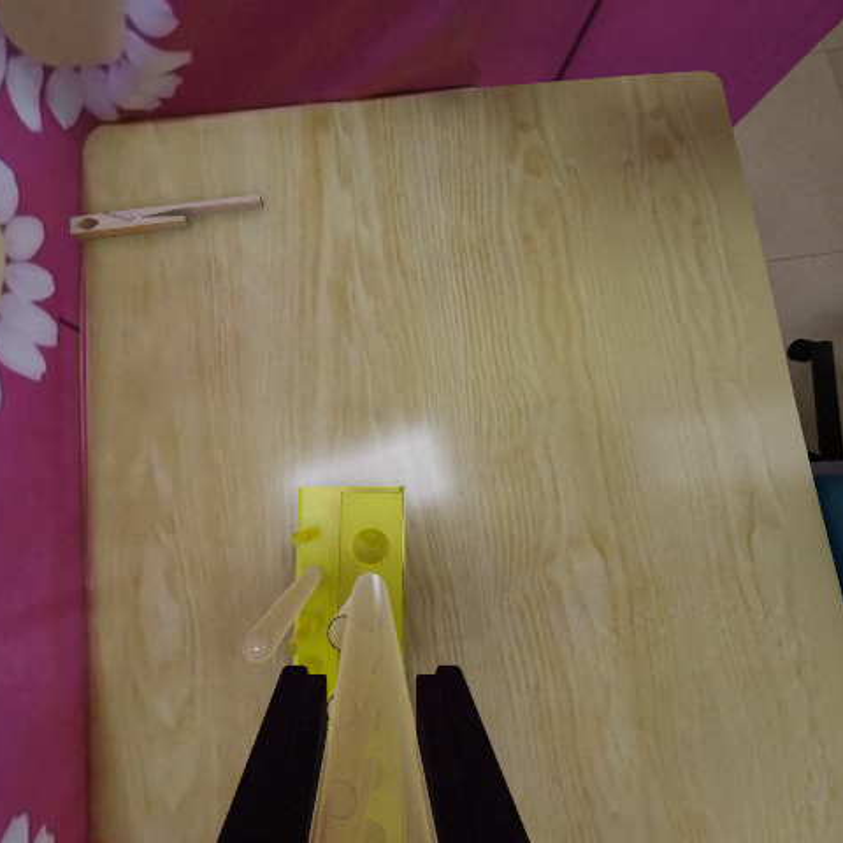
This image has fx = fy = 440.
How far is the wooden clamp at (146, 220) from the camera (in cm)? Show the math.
Actual span: about 16.6 cm
Opposite edges: (70, 230), (263, 206)
Span in the image = sqrt((263 - 70)^2 + (230 - 206)^2) = 194 px
Distance = focal length * actual span / span in the image = 440 * 16.6 / 194 = 37.6 cm
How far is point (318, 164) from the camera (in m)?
0.405
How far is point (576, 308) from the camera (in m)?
0.384
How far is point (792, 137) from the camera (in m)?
1.227
